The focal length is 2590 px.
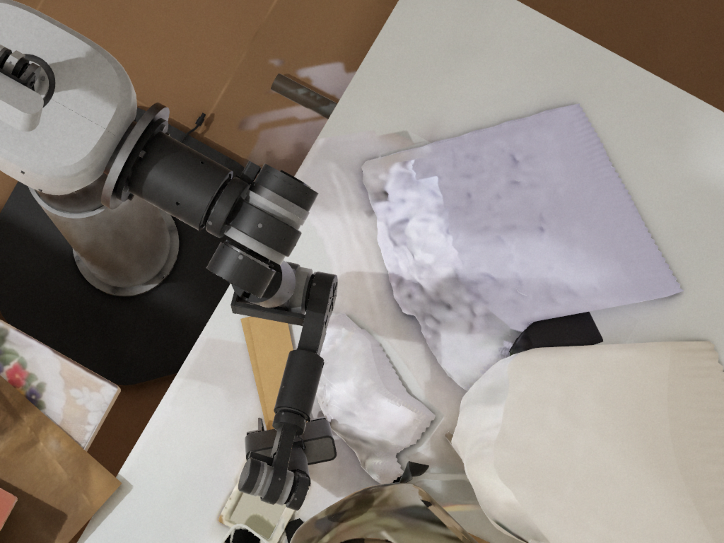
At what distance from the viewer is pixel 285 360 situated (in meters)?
4.42

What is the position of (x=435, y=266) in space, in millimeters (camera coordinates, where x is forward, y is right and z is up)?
(4370, 125, 9)

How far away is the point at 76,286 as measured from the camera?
17.026 feet

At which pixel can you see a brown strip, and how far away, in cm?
[252, 355], 442.9 cm

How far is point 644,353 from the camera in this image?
4.36 m

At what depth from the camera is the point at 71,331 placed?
5.18m

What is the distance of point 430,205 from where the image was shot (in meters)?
4.41

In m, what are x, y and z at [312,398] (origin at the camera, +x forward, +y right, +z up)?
(4.162, -0.080, -0.204)

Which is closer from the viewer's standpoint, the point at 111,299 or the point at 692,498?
the point at 692,498

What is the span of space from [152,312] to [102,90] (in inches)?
55.85

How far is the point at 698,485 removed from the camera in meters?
4.30

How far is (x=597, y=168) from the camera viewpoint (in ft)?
14.61

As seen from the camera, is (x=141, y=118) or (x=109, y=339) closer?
(x=141, y=118)

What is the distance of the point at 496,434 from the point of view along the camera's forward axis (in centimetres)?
427.0

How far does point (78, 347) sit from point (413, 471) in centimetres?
110.4

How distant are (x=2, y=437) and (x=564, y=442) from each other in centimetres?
94.8

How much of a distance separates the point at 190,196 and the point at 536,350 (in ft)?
2.62
